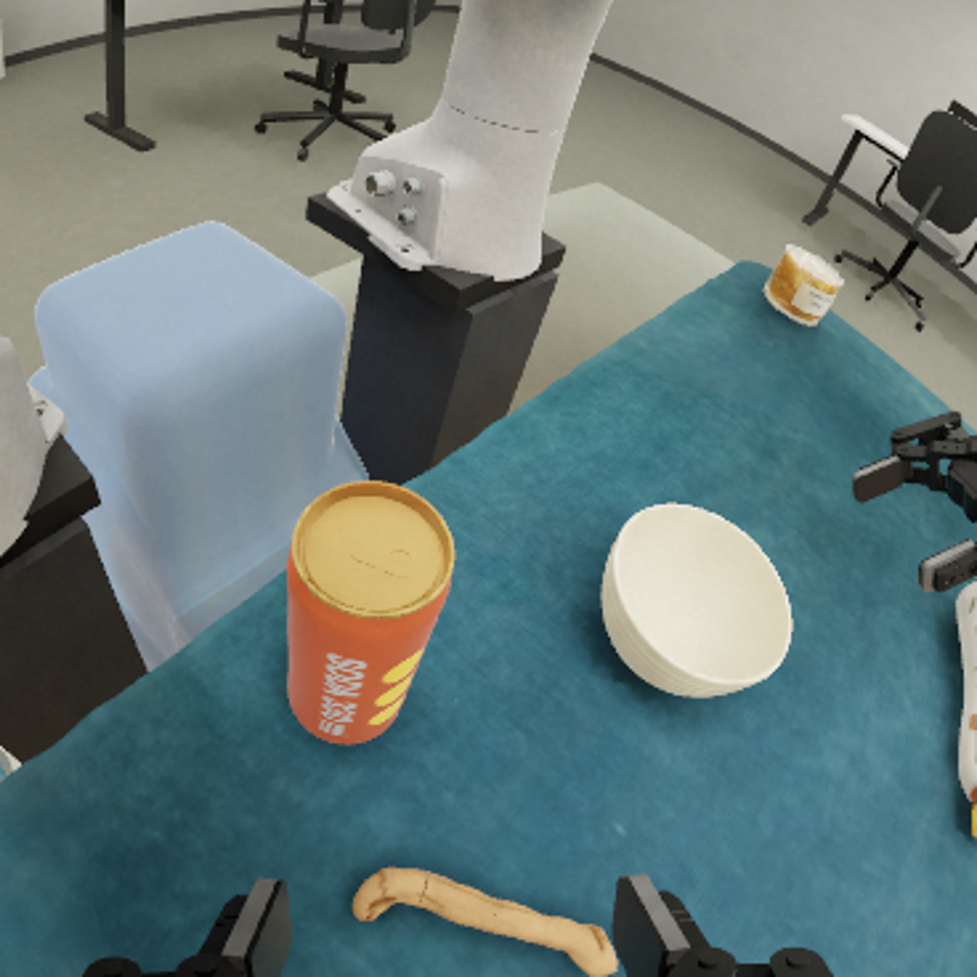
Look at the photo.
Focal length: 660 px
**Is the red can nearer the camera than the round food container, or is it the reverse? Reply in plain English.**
The red can is closest.

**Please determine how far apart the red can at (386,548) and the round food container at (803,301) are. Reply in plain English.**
approx 705 millimeters

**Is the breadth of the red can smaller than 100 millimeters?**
yes

